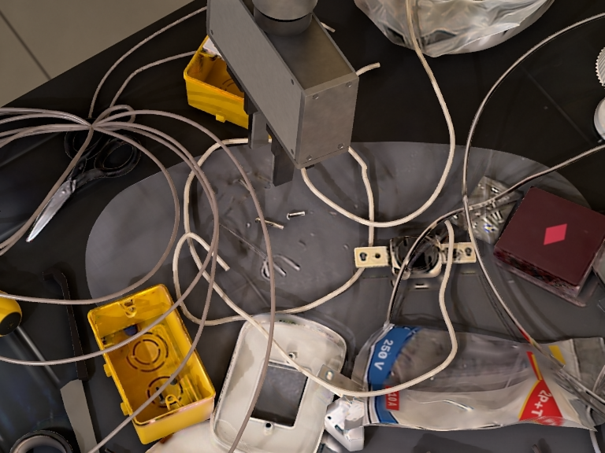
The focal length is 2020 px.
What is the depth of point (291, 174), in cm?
157.9
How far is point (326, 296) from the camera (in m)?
1.593
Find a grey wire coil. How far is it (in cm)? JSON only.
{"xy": [109, 127], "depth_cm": 165.3}
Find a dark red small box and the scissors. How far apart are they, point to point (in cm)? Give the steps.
Dark red small box: at (558, 244), depth: about 160.4 cm
Scissors: at (76, 180), depth: about 164.3 cm
Gap across the image: about 39.0 cm
Depth gap = 164.3 - 160.4 = 3.9 cm
Straight-line distance = sqrt(gap across the image^2 + depth gap^2) = sqrt(39.0^2 + 3.9^2) = 39.2 cm
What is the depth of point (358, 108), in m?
1.690
